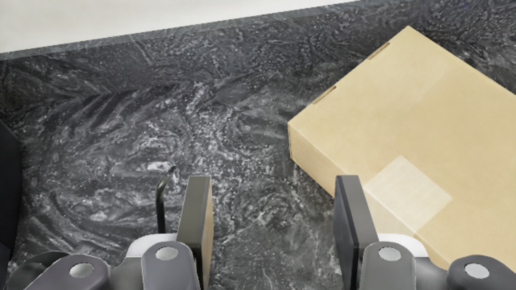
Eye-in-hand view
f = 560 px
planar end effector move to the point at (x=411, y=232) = right: 15.4 cm, then down: 23.7 cm
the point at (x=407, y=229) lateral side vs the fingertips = right
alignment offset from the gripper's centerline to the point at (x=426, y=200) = right: 17.3 cm, then down: 21.5 cm
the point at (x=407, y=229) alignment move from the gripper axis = right: 15.0 cm, then down: 23.6 cm
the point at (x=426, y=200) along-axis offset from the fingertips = 35.5 cm
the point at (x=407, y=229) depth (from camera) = 57.9 cm
